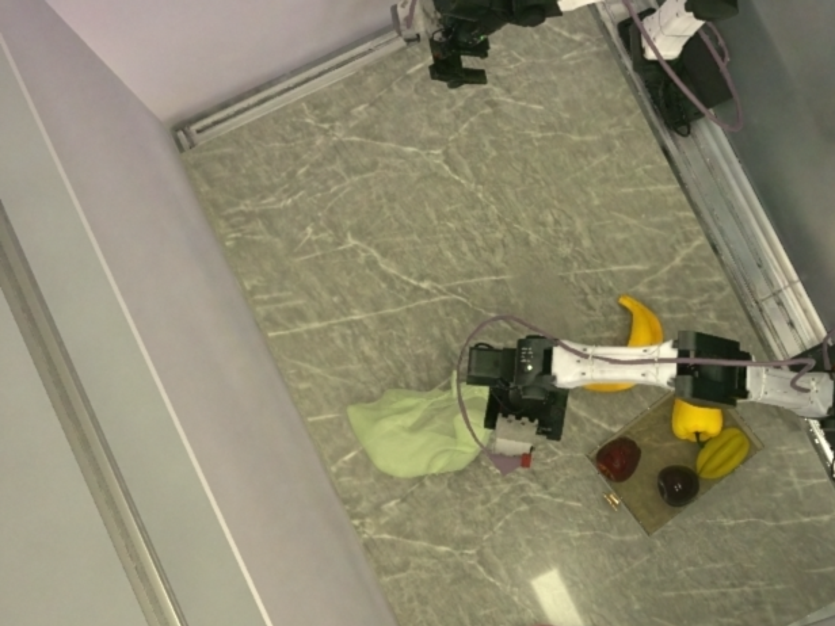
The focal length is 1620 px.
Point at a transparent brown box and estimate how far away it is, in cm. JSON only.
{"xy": [671, 446], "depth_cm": 248.7}
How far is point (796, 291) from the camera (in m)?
2.565
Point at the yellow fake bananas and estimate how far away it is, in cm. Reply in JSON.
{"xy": [651, 328], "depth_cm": 251.4}
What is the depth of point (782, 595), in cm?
250.9
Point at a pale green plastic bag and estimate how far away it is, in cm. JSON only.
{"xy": [392, 443], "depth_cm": 243.2}
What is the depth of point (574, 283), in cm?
258.9
